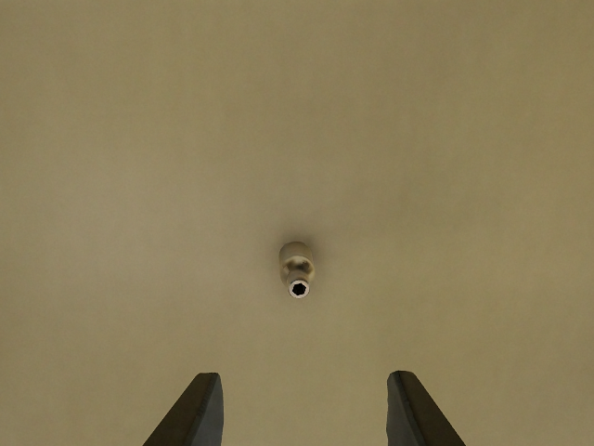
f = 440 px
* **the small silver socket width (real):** 0.01 m
